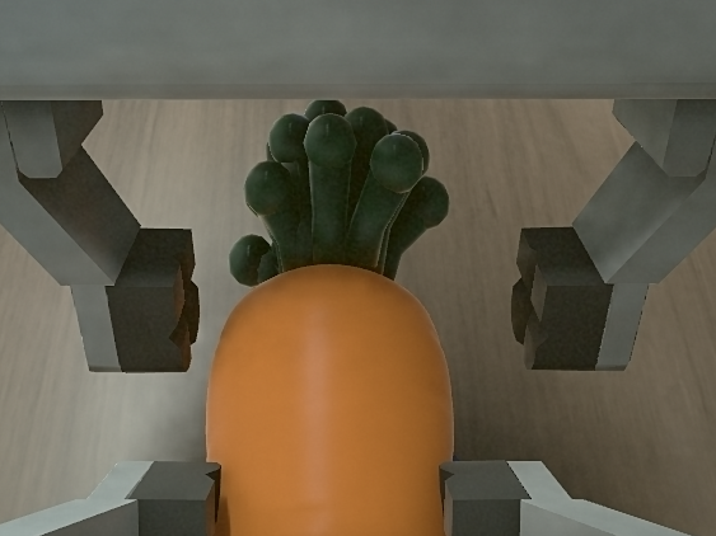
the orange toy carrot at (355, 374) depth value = 10 centimeters
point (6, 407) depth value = 27 centimeters
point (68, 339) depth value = 28 centimeters
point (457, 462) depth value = 11 centimeters
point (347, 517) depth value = 10 centimeters
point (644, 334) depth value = 29 centimeters
